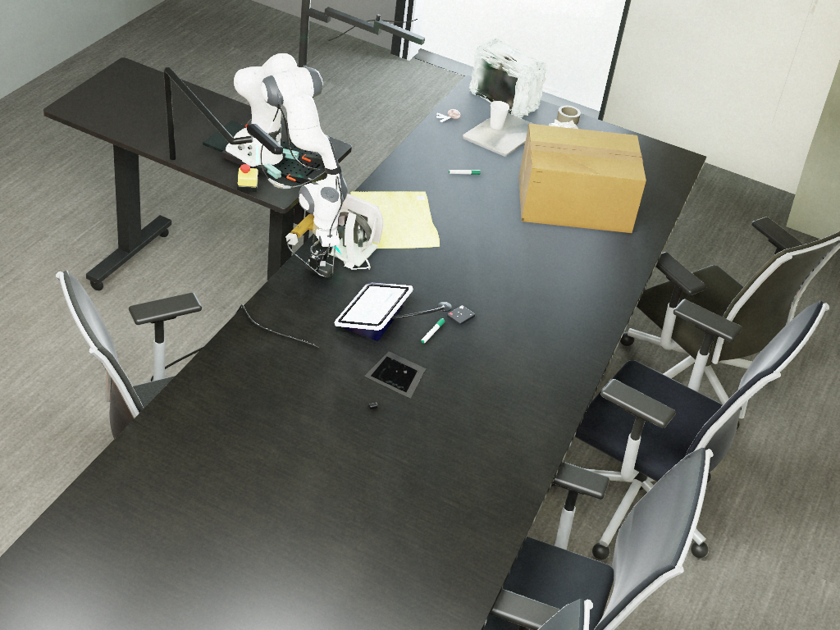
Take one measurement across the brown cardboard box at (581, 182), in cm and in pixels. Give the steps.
True span ≈ 41.4 cm
Opposite edges: (577, 227), (587, 129)
Apparent span = √((587 - 577)² + (227 - 129)²) = 99 px
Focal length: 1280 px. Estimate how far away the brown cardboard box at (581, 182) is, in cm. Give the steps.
Depth = focal length × true span / apparent span = 1280 × 41.4 / 99 = 535.3 cm
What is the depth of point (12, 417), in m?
5.037
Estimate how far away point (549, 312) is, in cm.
473.3
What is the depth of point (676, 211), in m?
5.332
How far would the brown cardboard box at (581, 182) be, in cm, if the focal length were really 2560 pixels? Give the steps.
Depth = focal length × true span / apparent span = 2560 × 41.4 / 99 = 1070.5 cm
